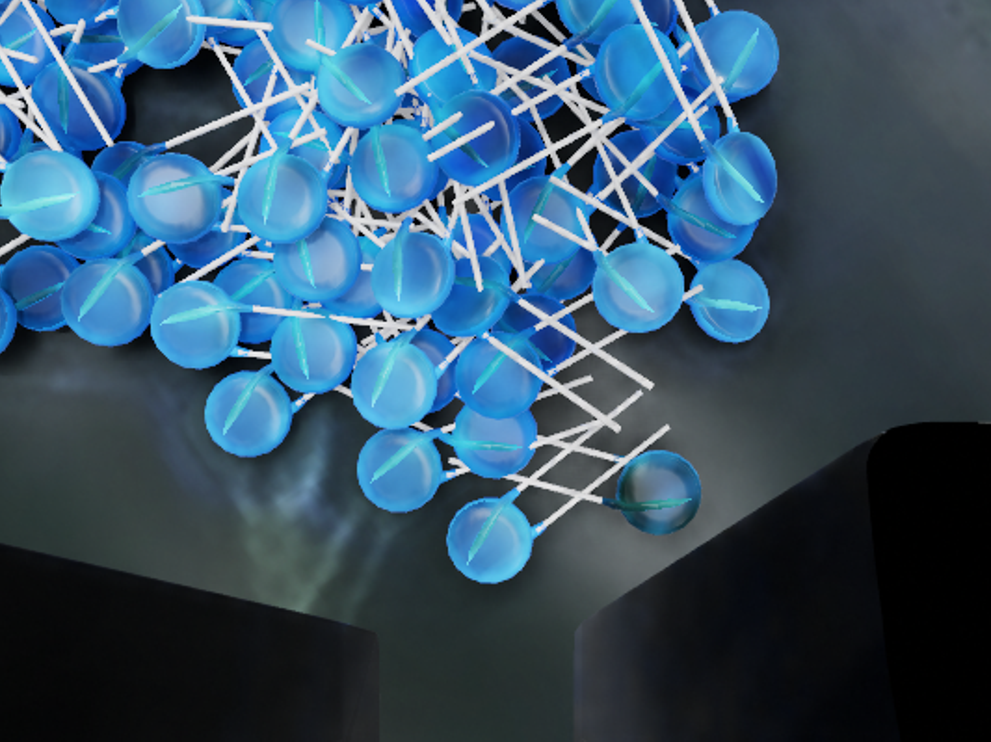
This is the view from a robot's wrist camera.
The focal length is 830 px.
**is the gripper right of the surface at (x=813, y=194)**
No

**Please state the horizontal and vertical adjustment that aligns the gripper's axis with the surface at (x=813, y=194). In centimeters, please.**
Right by 5.1 centimeters / up by 6.2 centimeters

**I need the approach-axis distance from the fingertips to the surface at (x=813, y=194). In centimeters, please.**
5.1 centimeters

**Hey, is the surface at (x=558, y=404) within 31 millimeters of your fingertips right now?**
No

